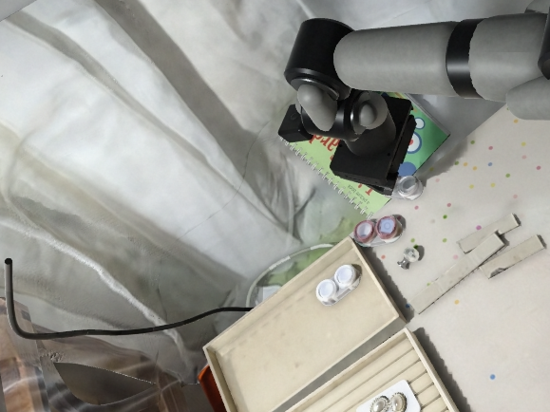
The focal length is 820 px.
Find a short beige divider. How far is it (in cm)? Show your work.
Location: (512, 253)
Edges: (484, 273), (540, 241)
Size in the image = sqrt((540 - 484)^2 + (273 - 241)^2) = 64 px
Actual size: about 6.8 cm
Distance = focal length * actual size / size in the image = 820 * 6.8 / 64 = 87.1 cm
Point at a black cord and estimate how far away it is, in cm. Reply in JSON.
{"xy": [9, 287], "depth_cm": 58.9}
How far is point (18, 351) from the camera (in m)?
0.783
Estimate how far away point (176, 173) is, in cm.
101.0
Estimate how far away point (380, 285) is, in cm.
90.1
